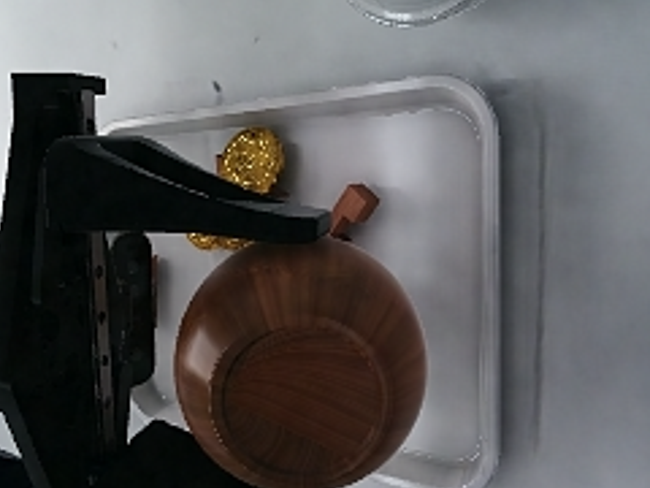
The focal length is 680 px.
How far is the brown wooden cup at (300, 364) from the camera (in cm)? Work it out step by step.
Actual size ≈ 6.9 cm
Opposite edges: (173, 364), (427, 364)
Size in pixels = 427 - 173 = 254 px
Depth = focal length × actual size / size in pixels = 680 × 6.9 / 254 = 18.5 cm
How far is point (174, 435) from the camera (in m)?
0.248
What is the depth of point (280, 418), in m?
0.179
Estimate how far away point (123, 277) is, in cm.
29.4
